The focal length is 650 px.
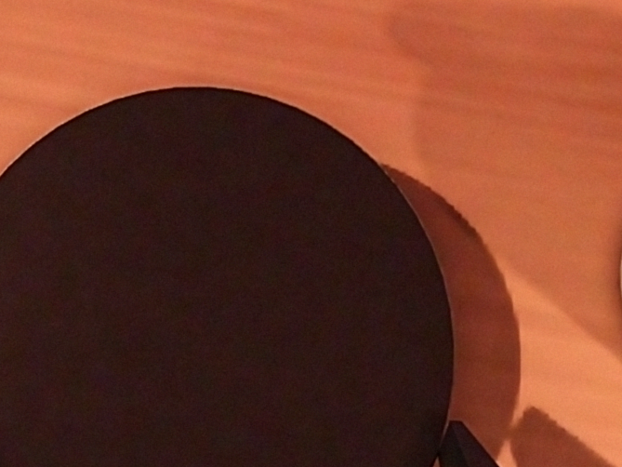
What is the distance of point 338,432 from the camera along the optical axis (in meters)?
0.115

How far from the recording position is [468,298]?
168 mm

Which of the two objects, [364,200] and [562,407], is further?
[562,407]

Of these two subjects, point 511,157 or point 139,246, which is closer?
point 139,246

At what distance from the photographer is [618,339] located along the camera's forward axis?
6.72 inches

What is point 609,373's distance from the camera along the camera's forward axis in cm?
16.8

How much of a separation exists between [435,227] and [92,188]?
0.090m

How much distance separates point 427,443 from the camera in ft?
0.383

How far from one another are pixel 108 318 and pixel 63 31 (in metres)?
0.097

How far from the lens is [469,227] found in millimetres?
172

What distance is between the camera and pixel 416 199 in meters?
0.172

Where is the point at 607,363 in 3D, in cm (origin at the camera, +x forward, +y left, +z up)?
(16.9, -6.9, -3.0)

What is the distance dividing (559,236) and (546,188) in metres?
0.013

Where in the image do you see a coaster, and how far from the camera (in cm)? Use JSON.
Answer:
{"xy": [239, 299], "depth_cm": 11.7}

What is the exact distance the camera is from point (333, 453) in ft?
0.375

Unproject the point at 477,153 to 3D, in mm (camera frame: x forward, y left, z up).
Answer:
(177, -43, 22)

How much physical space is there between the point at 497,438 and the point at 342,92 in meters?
0.092
